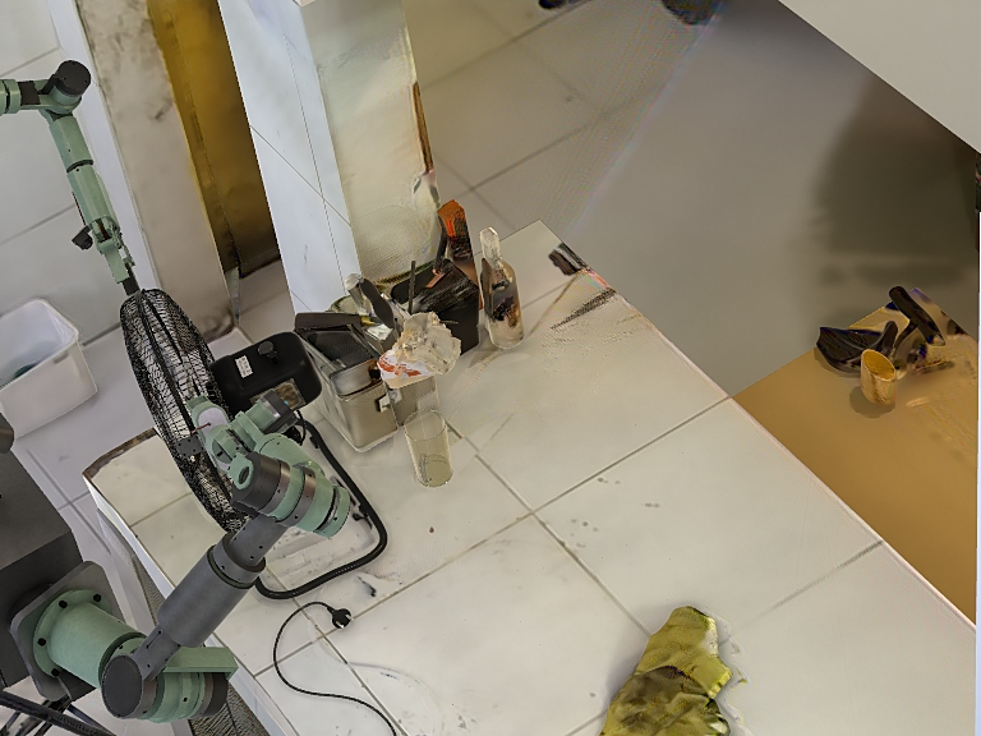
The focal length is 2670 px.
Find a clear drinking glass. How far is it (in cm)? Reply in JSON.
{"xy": [432, 426], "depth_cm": 434.9}
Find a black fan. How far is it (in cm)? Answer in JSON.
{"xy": [242, 368], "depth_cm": 413.7}
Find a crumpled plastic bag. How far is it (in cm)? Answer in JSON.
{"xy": [425, 358], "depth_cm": 427.6}
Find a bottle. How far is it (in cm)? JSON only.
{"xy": [507, 298], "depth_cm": 448.4}
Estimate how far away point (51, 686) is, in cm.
365.3
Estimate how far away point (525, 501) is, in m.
4.323
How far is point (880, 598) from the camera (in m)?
4.096
